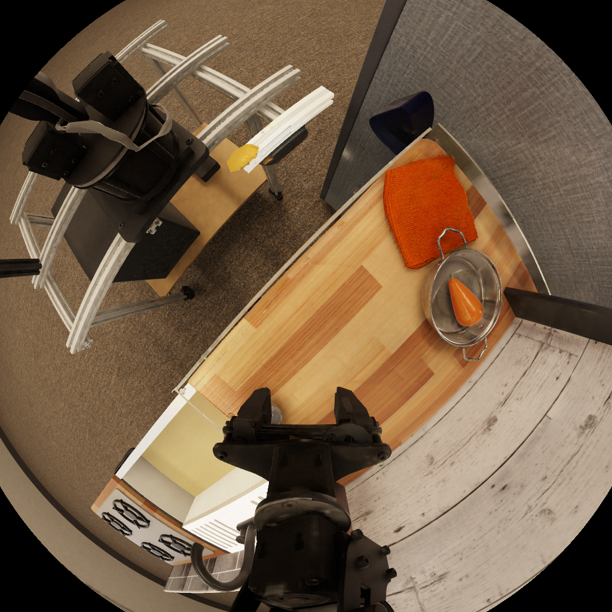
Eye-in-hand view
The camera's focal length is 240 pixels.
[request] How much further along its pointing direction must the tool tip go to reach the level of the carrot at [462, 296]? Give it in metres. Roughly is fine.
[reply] roughly 0.04m
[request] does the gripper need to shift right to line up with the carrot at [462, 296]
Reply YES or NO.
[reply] YES
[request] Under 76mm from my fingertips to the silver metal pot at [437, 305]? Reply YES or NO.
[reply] NO
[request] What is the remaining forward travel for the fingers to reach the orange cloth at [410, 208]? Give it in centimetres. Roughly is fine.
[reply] roughly 5cm
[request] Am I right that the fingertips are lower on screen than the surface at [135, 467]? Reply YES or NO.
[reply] NO
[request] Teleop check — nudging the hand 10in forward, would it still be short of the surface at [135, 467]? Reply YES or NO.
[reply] NO
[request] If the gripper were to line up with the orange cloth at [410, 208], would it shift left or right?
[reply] right
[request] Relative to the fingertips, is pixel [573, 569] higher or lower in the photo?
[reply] lower
